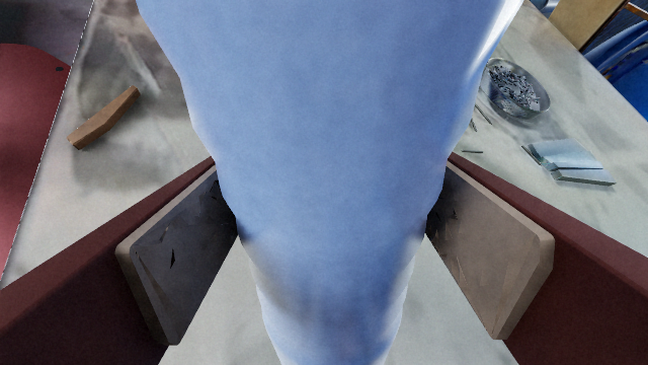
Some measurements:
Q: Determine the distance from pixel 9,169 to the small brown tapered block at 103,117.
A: around 41.5 centimeters
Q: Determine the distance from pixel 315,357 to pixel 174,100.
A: around 23.5 centimeters
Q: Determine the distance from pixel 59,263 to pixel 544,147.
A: around 47.4 centimeters
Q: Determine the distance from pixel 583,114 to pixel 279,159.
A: around 66.4 centimeters
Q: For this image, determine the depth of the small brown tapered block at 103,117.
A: around 17.9 centimeters
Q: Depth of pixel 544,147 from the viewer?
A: around 33.6 centimeters
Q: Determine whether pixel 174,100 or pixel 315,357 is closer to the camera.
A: pixel 315,357
